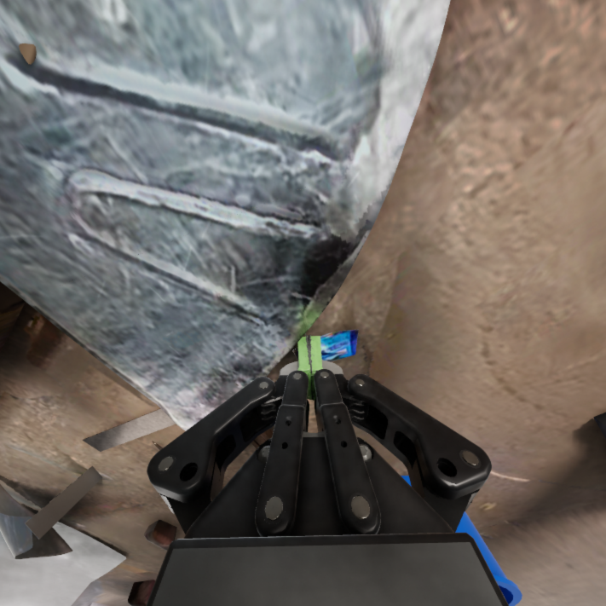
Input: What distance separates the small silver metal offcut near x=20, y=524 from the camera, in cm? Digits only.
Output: 19.6
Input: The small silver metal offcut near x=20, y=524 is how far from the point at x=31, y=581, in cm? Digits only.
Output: 56.2
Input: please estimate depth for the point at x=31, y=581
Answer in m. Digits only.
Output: 0.432
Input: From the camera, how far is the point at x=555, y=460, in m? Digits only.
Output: 0.239
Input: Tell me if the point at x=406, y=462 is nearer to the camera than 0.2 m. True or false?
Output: true
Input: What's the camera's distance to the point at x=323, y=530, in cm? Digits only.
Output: 5.9
